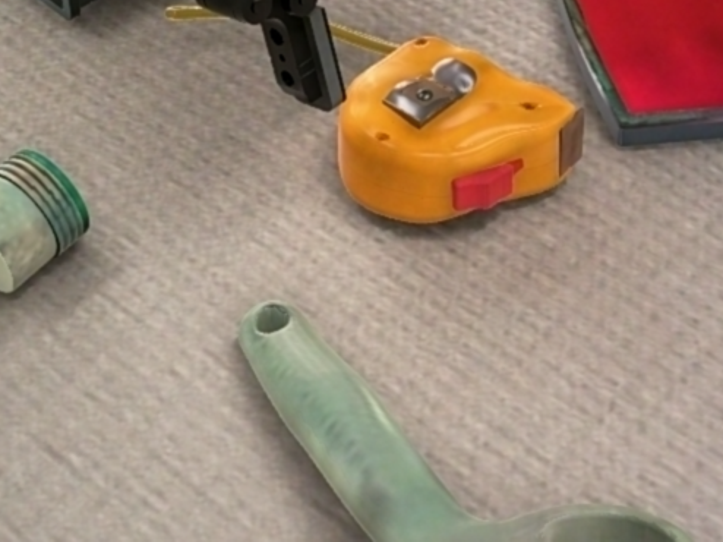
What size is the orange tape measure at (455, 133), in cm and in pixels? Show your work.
Actual size ≈ 8.9 cm
Edge pixels: (339, 117), (582, 152)
Size in pixels = √((582 − 339)² + (152 − 117)²) = 246 px
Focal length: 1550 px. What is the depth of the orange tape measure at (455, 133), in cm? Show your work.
Distance = focal length × actual size ÷ size in pixels = 1550 × 8.9 ÷ 246 = 56.1 cm
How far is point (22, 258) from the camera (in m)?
0.52
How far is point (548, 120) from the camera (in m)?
0.54
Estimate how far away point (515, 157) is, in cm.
53.9
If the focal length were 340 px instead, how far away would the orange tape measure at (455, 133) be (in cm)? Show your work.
Distance = focal length × actual size ÷ size in pixels = 340 × 8.9 ÷ 246 = 12.3 cm
